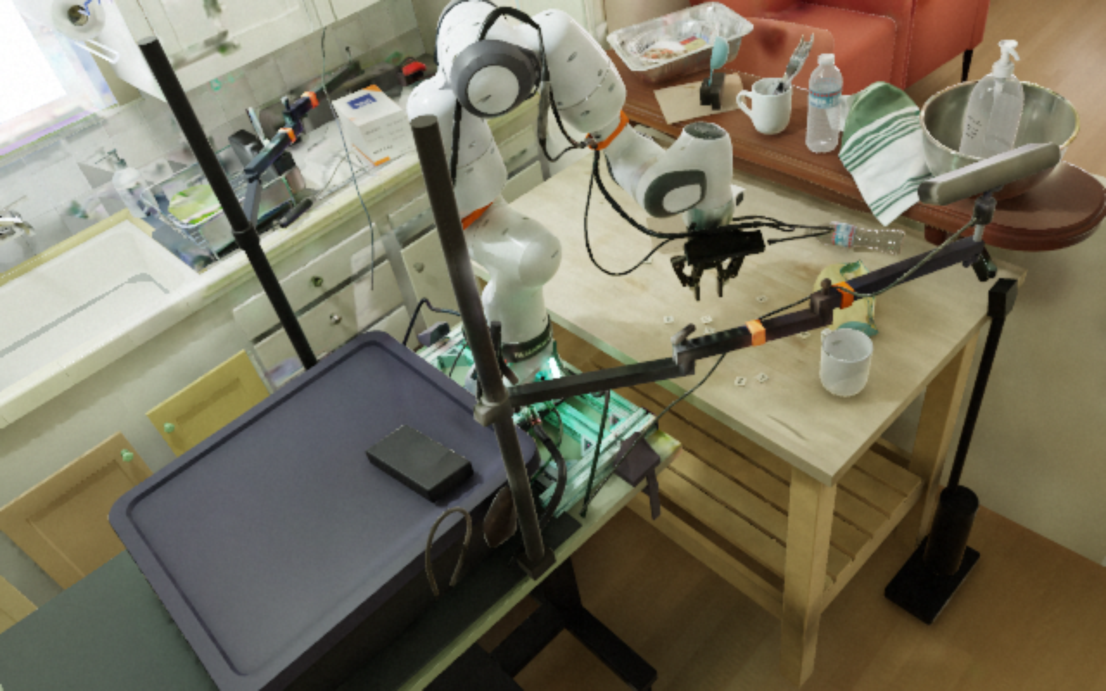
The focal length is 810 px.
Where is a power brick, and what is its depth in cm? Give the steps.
Location: (410, 455)
Endpoints: (404, 485), (433, 440)
Apparent size = √((433 − 404)² + (485 − 440)²) = 54 px
Real size ≈ 8.2 cm
Depth = focal length × real size ÷ apparent size = 810 × 8.2 ÷ 54 = 123.0 cm
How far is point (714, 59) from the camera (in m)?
1.82
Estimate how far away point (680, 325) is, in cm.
161.8
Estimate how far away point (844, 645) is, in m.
2.04
